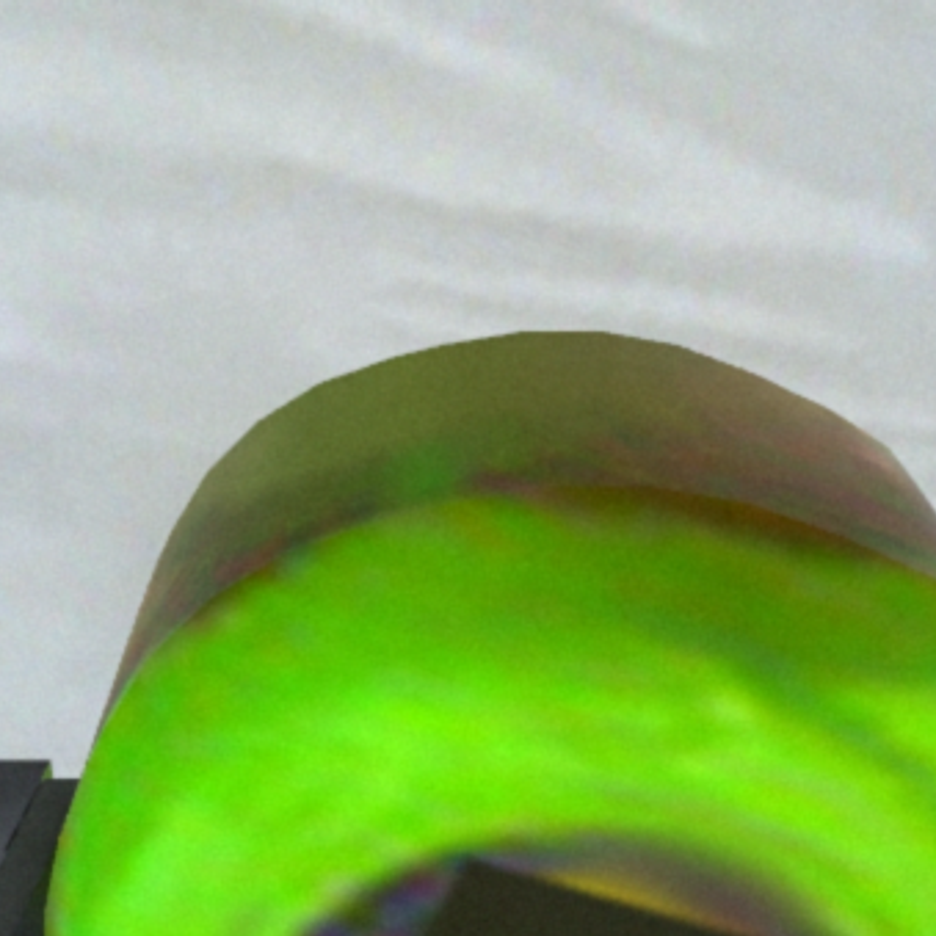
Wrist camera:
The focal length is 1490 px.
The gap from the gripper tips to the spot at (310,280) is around 6 cm.
